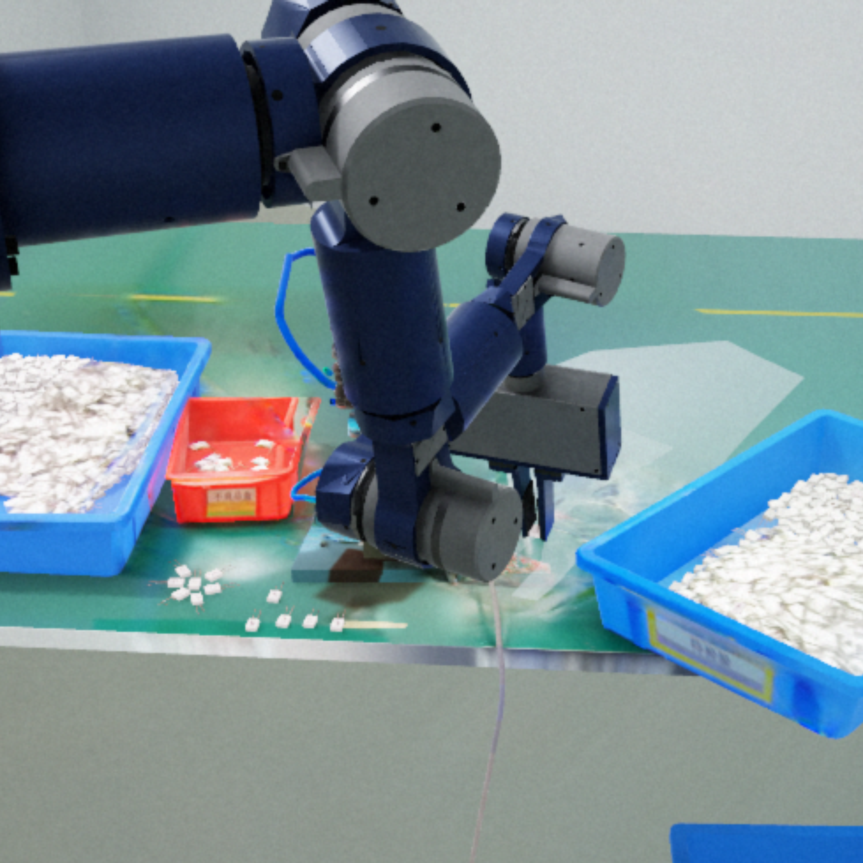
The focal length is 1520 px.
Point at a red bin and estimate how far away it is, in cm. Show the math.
Location: (288, 419)
Opposite edges: (169, 459), (304, 459)
Span in the image = 304 - 169 = 135 px
Real span ≈ 14.4 cm
Depth = focal length × real span / span in the image = 1520 × 14.4 / 135 = 162.1 cm
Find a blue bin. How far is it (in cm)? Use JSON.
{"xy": [802, 680], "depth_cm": 129.9}
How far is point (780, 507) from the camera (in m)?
1.617
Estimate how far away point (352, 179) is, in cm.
65.6
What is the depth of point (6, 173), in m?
0.629
